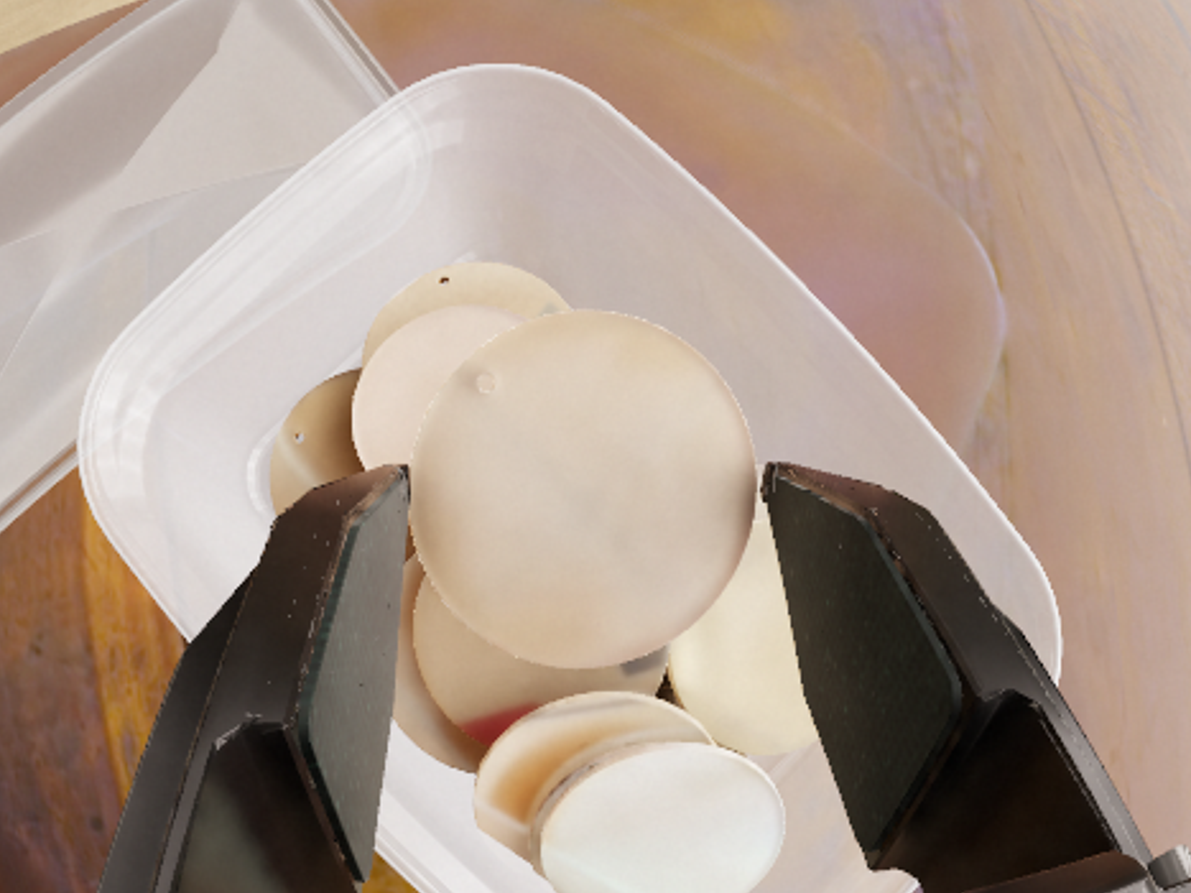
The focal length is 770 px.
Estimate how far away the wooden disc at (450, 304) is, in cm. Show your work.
Real size ≈ 4.0 cm
Edge pixels: (370, 327), (540, 279)
Apparent size = √((540 − 370)² + (327 − 279)²) = 177 px
Distance = focal length × real size ÷ apparent size = 770 × 4.0 ÷ 177 = 17.4 cm
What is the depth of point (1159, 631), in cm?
18.6
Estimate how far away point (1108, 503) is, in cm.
18.8
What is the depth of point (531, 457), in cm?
10.1
